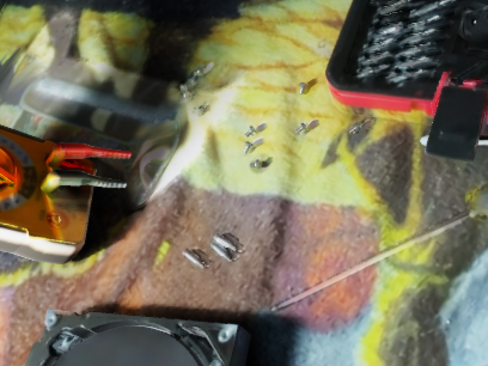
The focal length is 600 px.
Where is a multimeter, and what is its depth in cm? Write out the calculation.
Location: (12, 175)
Edge pixels: (12, 253), (40, 138)
Size in pixels = sqrt((40 - 12)^2 + (253 - 138)^2) = 118 px
Physical size: about 6.3 cm
Distance from the camera = focal length * physical size / size in pixels = 600 * 6.3 / 118 = 32.0 cm
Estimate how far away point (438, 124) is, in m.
0.278
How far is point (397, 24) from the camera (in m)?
0.333
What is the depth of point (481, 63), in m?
0.301
